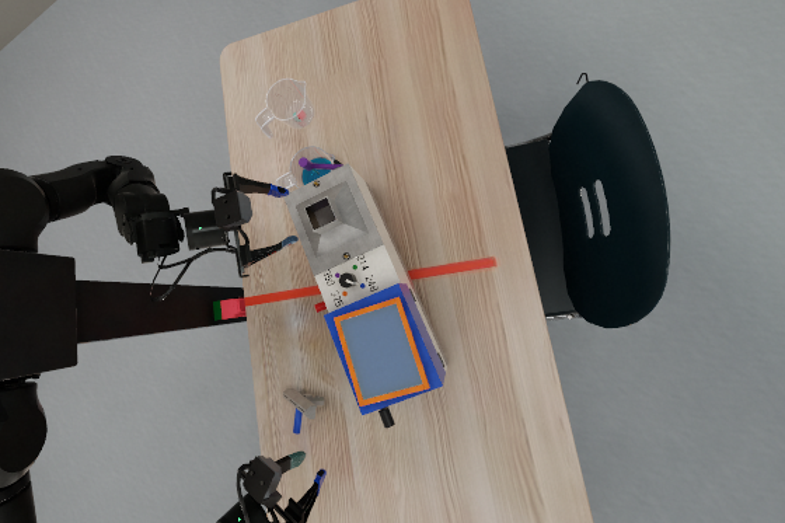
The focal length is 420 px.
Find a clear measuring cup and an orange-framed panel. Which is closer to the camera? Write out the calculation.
Clear measuring cup: pixel (299, 114), depth ≈ 88.0 cm
Orange-framed panel: pixel (391, 340), depth ≈ 64.2 cm
Comparison: 64.2 < 88.0
Closer to the camera: orange-framed panel
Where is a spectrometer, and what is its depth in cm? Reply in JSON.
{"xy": [348, 281], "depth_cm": 68.6}
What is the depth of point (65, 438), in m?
1.931
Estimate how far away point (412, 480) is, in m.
0.800
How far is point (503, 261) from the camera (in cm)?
80.3
